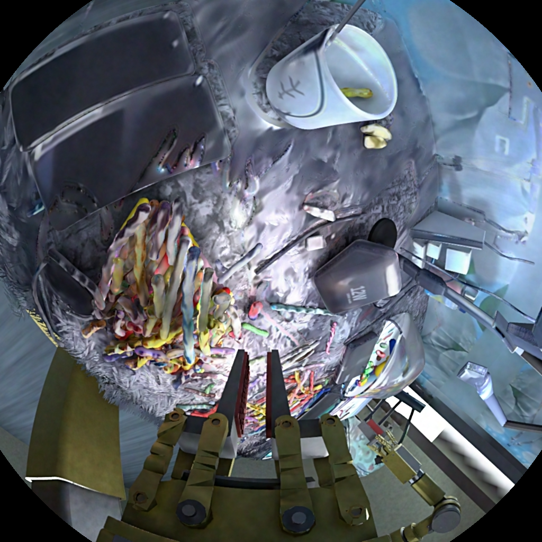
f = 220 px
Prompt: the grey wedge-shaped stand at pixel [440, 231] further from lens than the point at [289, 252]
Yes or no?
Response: yes

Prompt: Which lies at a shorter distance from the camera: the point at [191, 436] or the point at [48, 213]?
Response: Going with the point at [191, 436].

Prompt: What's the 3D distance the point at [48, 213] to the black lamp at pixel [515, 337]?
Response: Around 33.9cm, point to point.

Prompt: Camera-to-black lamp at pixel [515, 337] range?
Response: Close to 7.3cm.

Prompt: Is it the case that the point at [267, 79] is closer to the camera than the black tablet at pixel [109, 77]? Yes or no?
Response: no

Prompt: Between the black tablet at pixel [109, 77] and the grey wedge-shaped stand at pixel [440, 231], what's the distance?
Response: Somewhere around 44.7cm.

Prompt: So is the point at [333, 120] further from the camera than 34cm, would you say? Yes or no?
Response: no

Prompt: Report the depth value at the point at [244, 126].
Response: It's roughly 16.4cm from the lens.

